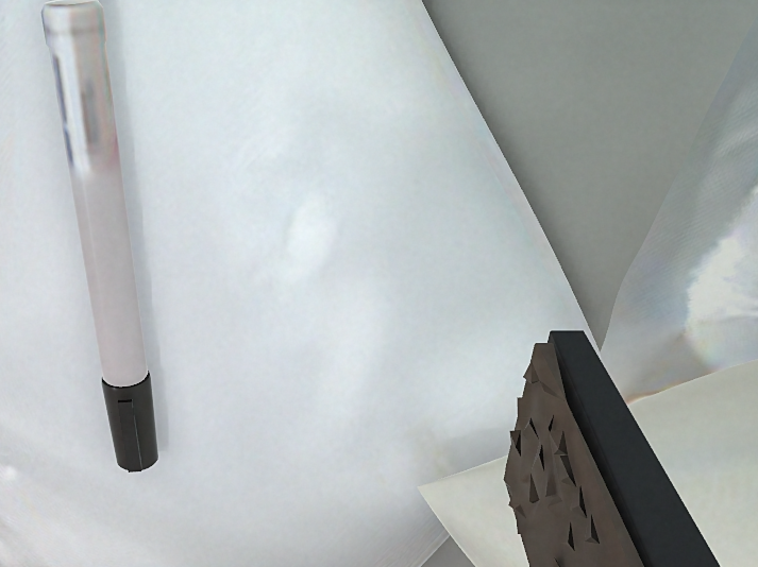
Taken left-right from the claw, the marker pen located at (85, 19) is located 4.0 cm to the left.
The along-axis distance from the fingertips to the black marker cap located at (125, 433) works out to 11.8 cm.
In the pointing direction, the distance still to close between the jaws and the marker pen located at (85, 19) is 13.8 cm.
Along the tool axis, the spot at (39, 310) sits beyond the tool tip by 13.7 cm.
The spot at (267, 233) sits 15.6 cm from the gripper's fingertips.
